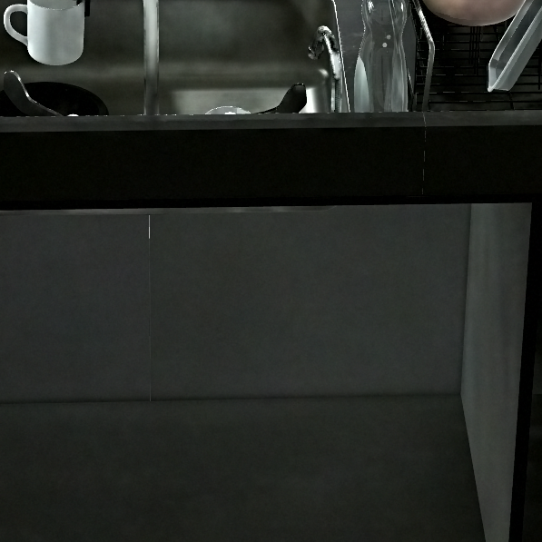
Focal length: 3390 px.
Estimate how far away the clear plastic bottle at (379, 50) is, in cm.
462.3
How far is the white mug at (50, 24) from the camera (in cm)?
461.9
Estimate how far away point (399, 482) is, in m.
5.09
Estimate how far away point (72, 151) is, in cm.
428.8
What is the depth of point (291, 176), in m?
4.33
